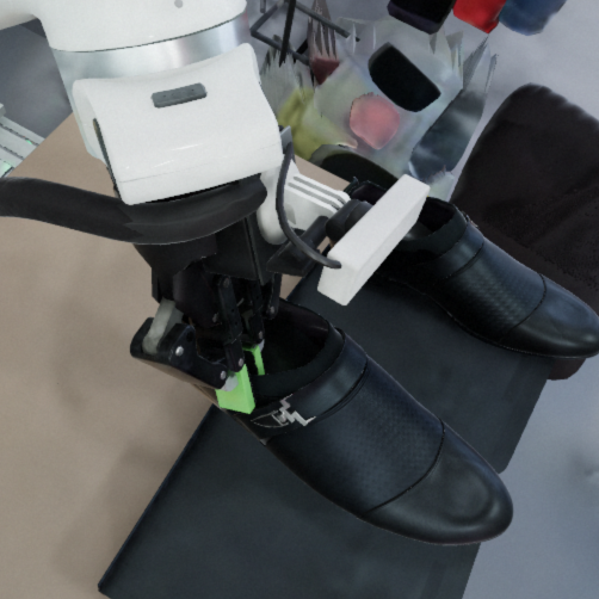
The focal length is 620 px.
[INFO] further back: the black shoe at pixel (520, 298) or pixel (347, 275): the black shoe at pixel (520, 298)
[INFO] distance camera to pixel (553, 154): 1225 millimetres
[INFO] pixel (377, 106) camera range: 1814 millimetres
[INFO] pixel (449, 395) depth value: 557 millimetres
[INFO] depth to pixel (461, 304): 563 millimetres
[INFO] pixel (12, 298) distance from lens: 644 millimetres
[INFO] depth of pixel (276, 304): 396 millimetres
